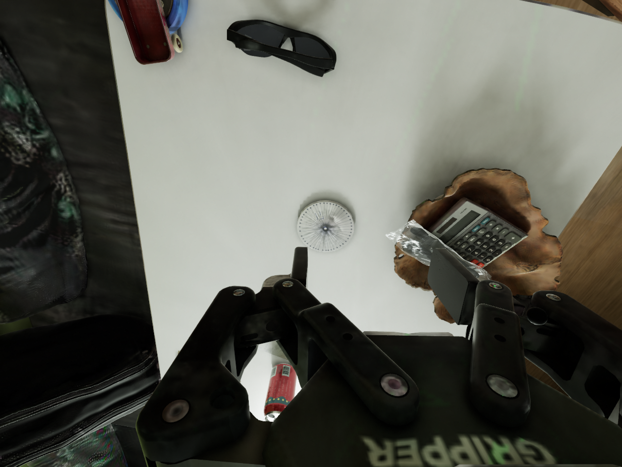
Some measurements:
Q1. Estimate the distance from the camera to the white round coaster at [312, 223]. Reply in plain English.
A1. The distance between the camera and the white round coaster at [312, 223] comes out to 53 centimeters.

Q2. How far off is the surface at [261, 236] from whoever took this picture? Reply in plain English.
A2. The distance from the camera to the surface at [261, 236] is 56 centimeters.

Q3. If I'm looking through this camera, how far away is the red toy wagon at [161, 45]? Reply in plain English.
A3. The red toy wagon at [161, 45] sits 39 centimeters from the camera.

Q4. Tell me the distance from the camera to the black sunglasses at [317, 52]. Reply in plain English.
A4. The picture puts the black sunglasses at [317, 52] at a depth of 39 centimeters.

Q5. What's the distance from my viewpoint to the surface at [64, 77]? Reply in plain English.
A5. The range from the camera to the surface at [64, 77] is 64 centimeters.

